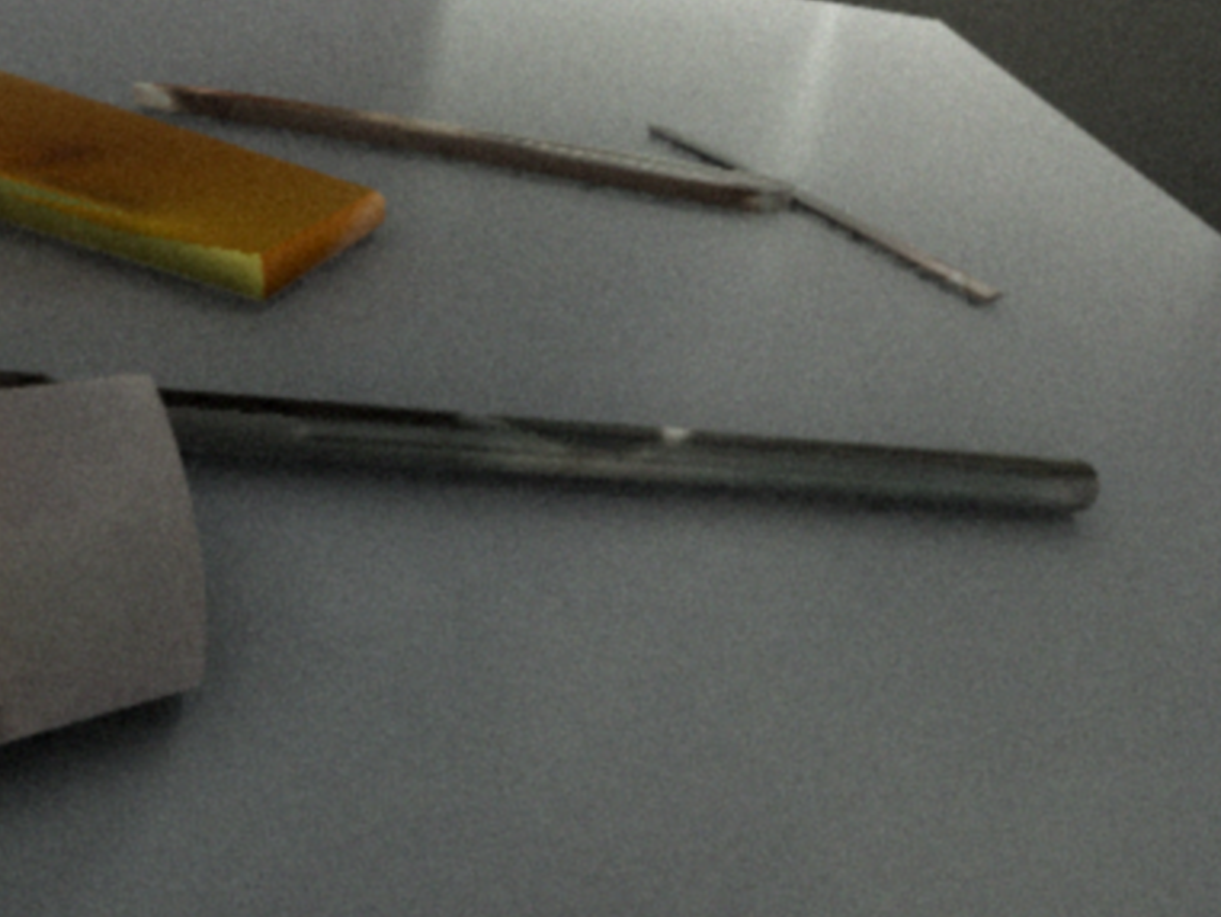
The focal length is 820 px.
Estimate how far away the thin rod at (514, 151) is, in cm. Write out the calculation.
True size ~ 16.3 cm
Edges: (135, 85), (790, 200)
Apparent size = sqrt((790 - 135)**2 + (200 - 85)**2) = 665 px
Distance = focal length * true size / apparent size = 820 * 16.3 / 665 = 20.1 cm
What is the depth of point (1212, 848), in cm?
6.5
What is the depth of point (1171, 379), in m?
0.145
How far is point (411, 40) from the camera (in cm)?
35.3
